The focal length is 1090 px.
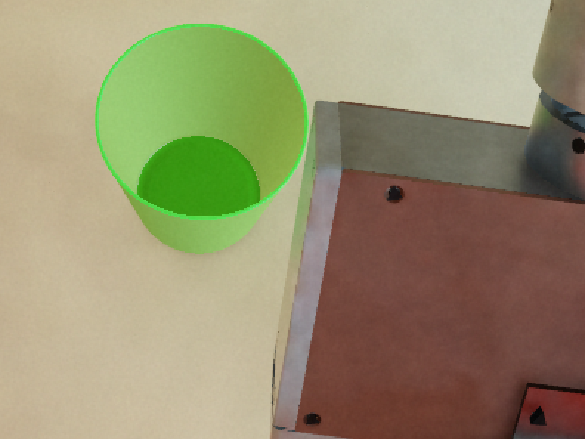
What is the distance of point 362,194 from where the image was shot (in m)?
0.25

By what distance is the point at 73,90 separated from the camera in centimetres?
47.6

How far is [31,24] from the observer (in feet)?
1.59

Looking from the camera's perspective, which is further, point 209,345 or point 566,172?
point 209,345

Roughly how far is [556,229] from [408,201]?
36 mm

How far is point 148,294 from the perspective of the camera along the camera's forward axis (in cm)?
45.2

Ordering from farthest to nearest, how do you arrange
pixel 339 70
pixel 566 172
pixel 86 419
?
pixel 339 70 > pixel 86 419 > pixel 566 172

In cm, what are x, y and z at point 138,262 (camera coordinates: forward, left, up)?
(45.5, 6.5, -1.8)

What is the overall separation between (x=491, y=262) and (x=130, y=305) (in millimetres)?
221

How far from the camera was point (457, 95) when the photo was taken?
0.49 meters

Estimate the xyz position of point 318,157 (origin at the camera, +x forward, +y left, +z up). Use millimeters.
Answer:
(257, -6, 15)

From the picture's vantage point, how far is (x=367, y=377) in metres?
0.28

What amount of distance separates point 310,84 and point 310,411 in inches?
9.14

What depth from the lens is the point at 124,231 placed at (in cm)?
45.9

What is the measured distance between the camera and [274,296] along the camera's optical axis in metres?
0.46

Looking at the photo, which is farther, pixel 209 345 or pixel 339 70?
pixel 339 70
